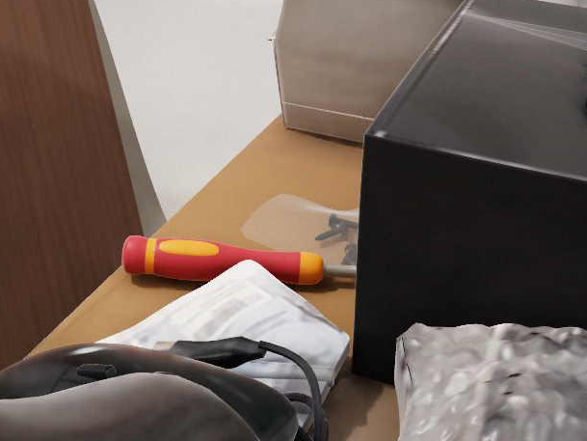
distance from camera to the point at 119,276 in cm? Leave out the unit.
41.5
Which has the lower depth value, the point at 306,142 or the point at 180,191?
point at 306,142
Going by depth from the camera, is the point at 479,91 the nearer one relative to the point at 94,65?
Yep.
How far is the point at 135,233 from the point at 33,382 in cm? Leave out the unit.
169.1
what depth is the point at 135,233 at
Report lengths in cm. Leave out the unit.
194.2
How far off is the point at 33,382 from whoever took this picture in cm? Leave out the unit.
27.2
